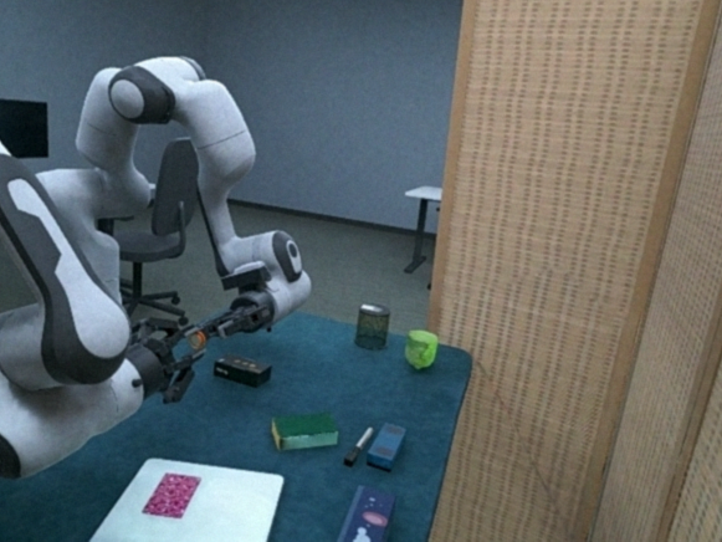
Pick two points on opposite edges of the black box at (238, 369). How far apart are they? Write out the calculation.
Physical span: about 12.2 cm
Edges: (214, 363), (269, 378)
Apparent span = sqrt((269 - 214)^2 + (378 - 363)^2) = 57 px
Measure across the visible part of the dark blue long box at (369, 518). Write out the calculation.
Physical span: about 6.2 cm
Edges: (348, 512), (391, 526)
Apparent span = sqrt((391 - 348)^2 + (526 - 512)^2) = 45 px
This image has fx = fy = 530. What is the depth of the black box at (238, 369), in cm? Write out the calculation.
Depth = focal length * physical span / apparent span = 530 * 12.2 / 57 = 113.4 cm
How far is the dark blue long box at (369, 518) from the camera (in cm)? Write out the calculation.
Depth = focal length * physical span / apparent span = 530 * 6.2 / 45 = 73.0 cm
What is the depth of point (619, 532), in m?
1.05
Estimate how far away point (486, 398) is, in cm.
143.1
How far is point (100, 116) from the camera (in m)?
1.04
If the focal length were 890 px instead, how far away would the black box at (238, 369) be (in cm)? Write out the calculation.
Depth = focal length * physical span / apparent span = 890 * 12.2 / 57 = 190.5 cm
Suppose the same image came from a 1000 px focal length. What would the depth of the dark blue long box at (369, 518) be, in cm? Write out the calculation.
Depth = focal length * physical span / apparent span = 1000 * 6.2 / 45 = 137.8 cm
